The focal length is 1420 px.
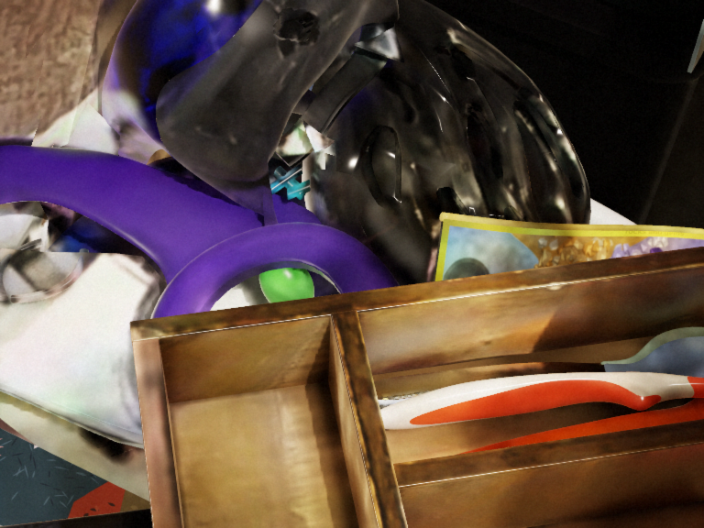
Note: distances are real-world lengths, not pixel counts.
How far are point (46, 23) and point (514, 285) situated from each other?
2.062 feet

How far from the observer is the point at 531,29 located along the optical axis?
112.7cm

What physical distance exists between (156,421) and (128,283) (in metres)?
0.560

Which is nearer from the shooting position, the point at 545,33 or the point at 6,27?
the point at 6,27

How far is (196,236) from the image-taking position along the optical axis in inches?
38.85

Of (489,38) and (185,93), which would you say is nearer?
(185,93)

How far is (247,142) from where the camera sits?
0.920 meters

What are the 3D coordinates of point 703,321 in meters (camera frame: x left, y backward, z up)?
(-0.132, -0.532, -0.021)

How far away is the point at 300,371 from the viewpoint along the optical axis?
50.9 centimetres

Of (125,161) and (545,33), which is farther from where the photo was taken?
(545,33)

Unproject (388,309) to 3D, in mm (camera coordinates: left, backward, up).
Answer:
(-12, -488, -16)

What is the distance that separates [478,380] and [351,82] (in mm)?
505

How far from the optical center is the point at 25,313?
1.033 metres

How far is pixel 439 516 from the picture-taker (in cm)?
46.6

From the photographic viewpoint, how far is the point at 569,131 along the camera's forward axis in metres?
1.214

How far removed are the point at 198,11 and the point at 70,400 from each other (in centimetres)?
28.3

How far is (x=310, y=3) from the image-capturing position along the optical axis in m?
0.909

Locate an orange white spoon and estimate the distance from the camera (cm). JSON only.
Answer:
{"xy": [431, 410], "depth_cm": 49.8}
